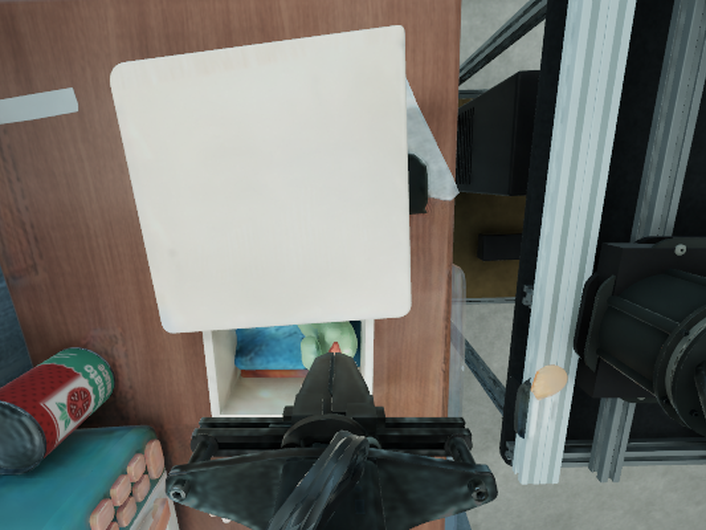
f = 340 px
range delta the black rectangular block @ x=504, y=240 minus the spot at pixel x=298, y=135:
598 millimetres.
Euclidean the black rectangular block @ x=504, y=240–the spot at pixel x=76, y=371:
768 millimetres.
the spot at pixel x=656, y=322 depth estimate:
243 millimetres.
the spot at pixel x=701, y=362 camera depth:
220 millimetres.
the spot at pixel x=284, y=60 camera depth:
167 millimetres.
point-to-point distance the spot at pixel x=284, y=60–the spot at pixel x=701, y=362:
301 millimetres.
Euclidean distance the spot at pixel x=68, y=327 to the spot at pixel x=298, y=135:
291 millimetres.
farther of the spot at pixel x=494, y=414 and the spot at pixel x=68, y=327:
The spot at pixel x=494, y=414.
